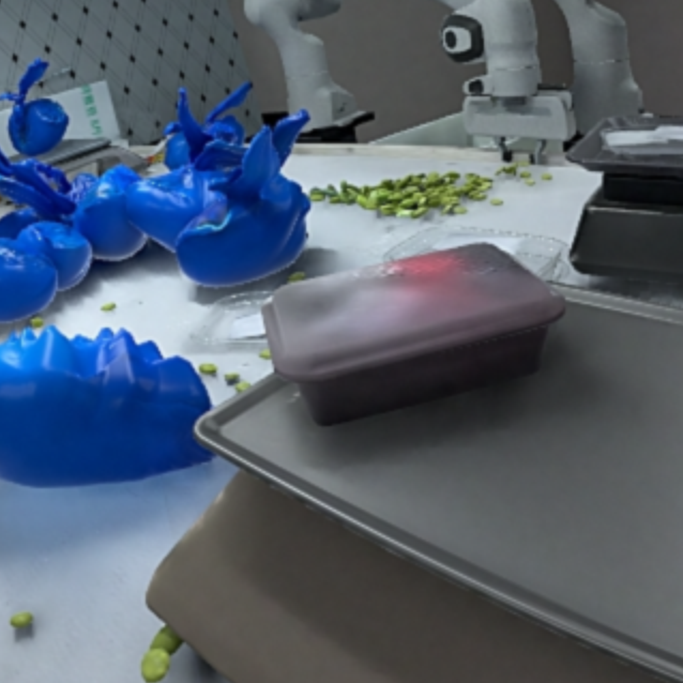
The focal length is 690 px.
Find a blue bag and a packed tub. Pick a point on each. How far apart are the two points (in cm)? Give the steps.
Blue bag: at (76, 260), depth ≈ 89.0 cm
Packed tub: at (337, 337), depth ≈ 32.1 cm
Difference across the image ≈ 34.3 cm
Depth difference = 89.0 - 32.1 = 56.9 cm
Straight-line distance = √(difference across the image² + depth difference²) = √(34.3² + 56.9²) = 66.4 cm
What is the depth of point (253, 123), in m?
2.444
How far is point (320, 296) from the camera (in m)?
0.368
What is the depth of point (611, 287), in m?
0.665
